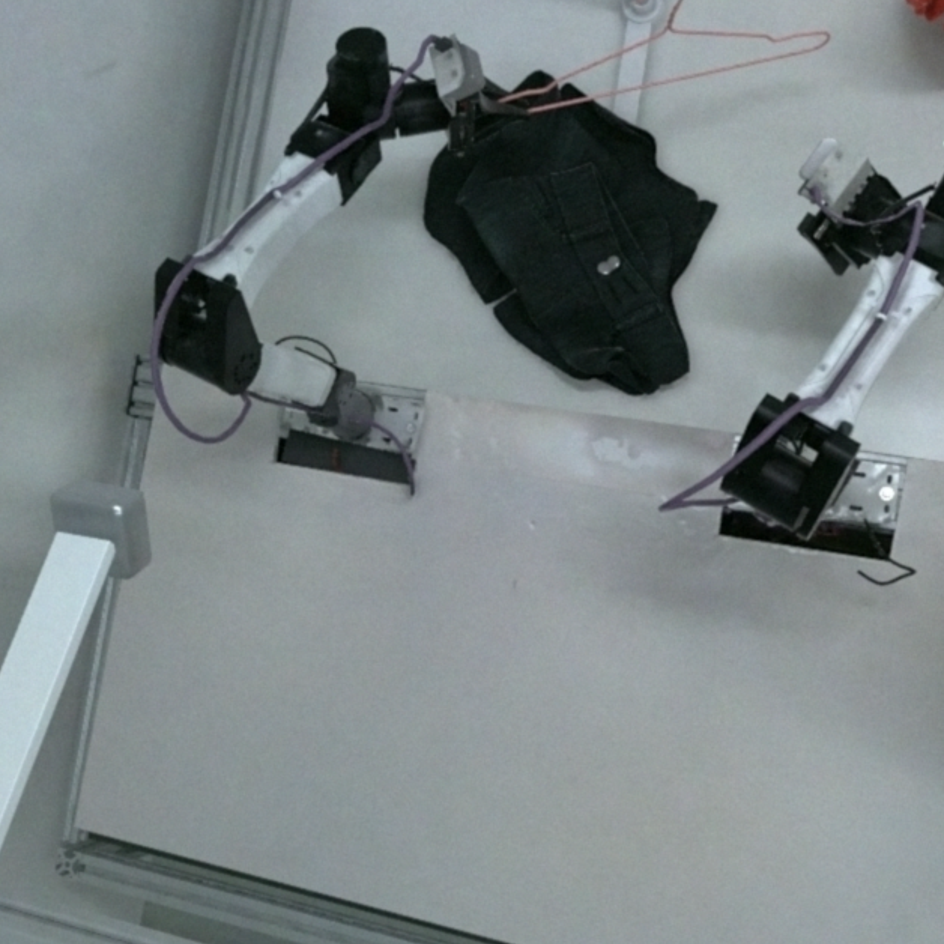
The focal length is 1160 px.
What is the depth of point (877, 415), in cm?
140.4
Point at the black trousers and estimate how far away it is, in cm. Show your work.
Location: (593, 310)
Edge pixels: (499, 321), (661, 170)
Apparent size = sqrt((661 - 499)^2 + (321 - 170)^2) = 221 px
Actual size: about 28.4 cm
Distance from the camera = focal length * actual size / apparent size = 1160 * 28.4 / 221 = 149.1 cm
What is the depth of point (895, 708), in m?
1.368
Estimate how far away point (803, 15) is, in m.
1.467
